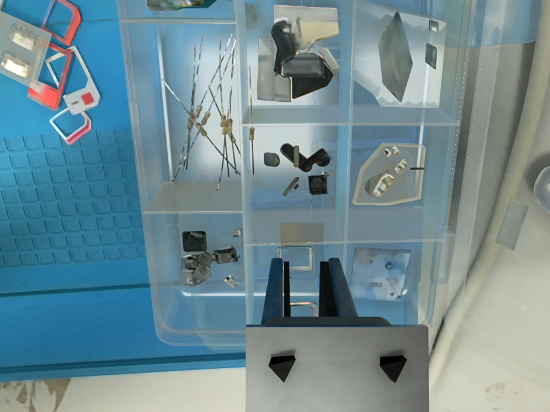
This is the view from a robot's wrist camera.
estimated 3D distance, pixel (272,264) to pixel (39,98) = 0.121 meters
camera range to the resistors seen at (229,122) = 0.186 meters
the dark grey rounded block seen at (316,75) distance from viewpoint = 0.191 meters
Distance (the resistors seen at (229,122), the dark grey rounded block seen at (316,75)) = 0.038 meters
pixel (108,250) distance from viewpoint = 0.242 meters
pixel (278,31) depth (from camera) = 0.184 meters
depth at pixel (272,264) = 0.181 meters
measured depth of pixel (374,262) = 0.223 meters
